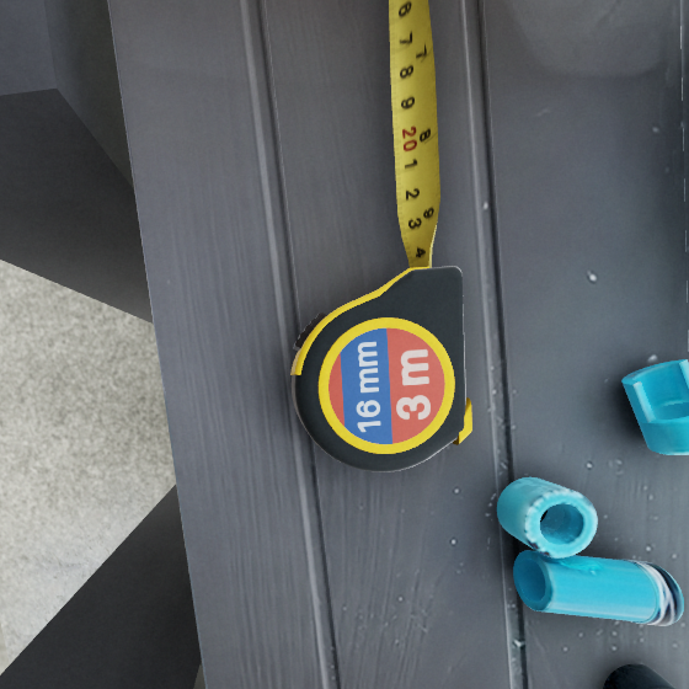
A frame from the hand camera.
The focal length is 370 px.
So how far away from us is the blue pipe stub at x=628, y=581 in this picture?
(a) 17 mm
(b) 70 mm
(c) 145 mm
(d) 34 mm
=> (c) 145 mm
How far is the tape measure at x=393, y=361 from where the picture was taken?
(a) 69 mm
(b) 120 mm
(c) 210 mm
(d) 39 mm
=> (b) 120 mm
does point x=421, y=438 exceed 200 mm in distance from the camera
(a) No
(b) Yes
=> (a) No
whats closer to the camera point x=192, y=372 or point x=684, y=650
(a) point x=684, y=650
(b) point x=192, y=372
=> (b) point x=192, y=372
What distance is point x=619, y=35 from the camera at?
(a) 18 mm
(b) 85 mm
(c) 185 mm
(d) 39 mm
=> (c) 185 mm
